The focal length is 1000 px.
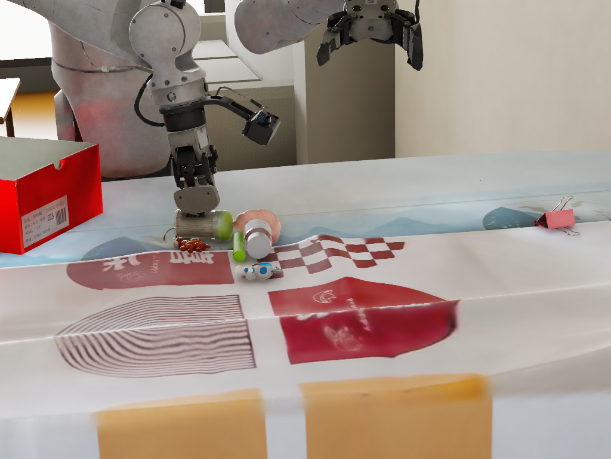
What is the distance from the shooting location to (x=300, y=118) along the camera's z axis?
3.355 meters

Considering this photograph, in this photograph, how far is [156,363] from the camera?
103.6cm

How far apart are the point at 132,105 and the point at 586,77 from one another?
891mm

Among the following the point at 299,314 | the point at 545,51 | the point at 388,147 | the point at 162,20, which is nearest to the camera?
the point at 299,314

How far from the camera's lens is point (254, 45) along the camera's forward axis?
173.0cm

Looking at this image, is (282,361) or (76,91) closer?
(282,361)

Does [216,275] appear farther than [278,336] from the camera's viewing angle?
Yes

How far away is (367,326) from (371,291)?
0.114 metres

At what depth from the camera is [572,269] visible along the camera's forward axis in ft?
4.158

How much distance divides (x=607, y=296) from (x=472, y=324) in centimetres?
17.9

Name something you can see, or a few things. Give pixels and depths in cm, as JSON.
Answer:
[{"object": "pink binder clip", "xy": [565, 216], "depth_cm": 141.5}, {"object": "green highlighter", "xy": [241, 253], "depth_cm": 131.5}]

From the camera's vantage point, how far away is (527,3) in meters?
2.202

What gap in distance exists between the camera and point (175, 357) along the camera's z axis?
1.047m

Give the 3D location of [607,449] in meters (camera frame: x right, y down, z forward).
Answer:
(0.303, 0.221, 0.999)

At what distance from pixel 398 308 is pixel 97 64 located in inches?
32.00

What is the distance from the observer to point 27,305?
119.5 cm

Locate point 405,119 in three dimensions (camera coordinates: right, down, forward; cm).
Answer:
(32.1, -35.3, 319.5)

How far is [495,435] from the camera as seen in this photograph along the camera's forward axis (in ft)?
3.234
